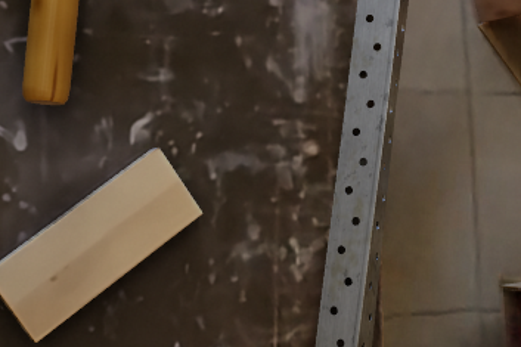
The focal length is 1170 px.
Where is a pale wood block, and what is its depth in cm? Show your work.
Pixel: (149, 185)
Edge pixels: (9, 308), (181, 181)
Size in the image = √((181 - 9)² + (308 - 181)²) = 214 px
Real size ≈ 13.4 cm
Distance from the camera = focal length · real size / size in the image = 1170 · 13.4 / 214 = 73.3 cm
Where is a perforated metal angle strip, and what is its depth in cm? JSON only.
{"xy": [384, 80], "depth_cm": 79.7}
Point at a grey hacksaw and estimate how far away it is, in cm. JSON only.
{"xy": [45, 21], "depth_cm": 73.1}
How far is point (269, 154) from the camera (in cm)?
78.8
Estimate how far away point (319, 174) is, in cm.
79.6
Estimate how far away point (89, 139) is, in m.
0.757
